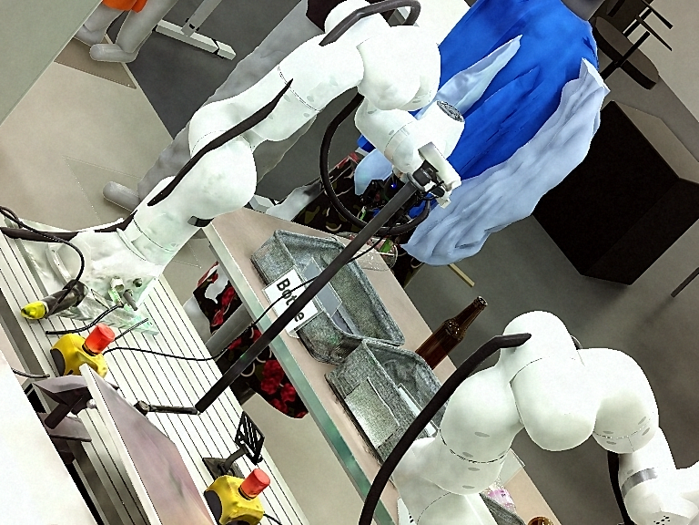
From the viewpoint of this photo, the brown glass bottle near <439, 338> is 383 centimeters away.
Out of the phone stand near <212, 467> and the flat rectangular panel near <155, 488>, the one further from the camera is the phone stand.
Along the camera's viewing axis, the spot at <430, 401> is 282 centimeters out.
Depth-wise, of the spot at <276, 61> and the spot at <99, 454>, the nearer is the spot at <99, 454>.
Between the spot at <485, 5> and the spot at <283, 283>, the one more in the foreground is the spot at <283, 283>.
